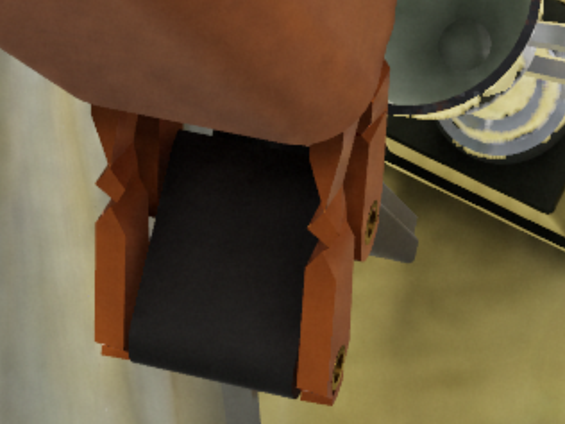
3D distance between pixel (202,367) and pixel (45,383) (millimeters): 81
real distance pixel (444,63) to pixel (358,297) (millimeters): 98
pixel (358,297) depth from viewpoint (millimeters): 495
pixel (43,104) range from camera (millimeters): 372
